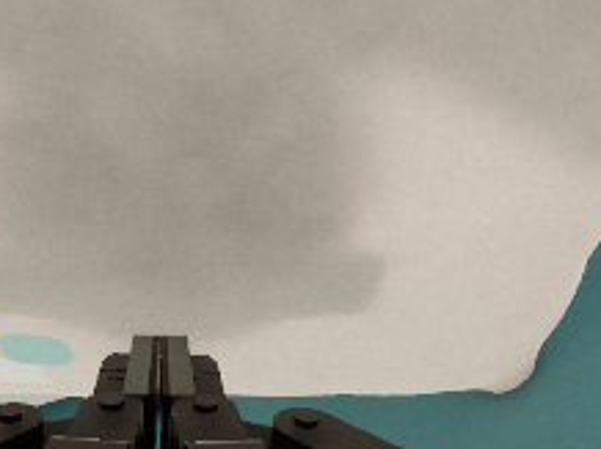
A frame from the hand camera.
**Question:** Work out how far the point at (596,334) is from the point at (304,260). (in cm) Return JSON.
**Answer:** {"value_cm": 28.7}

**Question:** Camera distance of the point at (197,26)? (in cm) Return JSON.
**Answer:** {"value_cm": 12.4}

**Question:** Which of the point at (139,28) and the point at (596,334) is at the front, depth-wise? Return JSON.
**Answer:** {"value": "point at (139,28)"}

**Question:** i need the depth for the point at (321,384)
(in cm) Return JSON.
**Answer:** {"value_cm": 26.5}

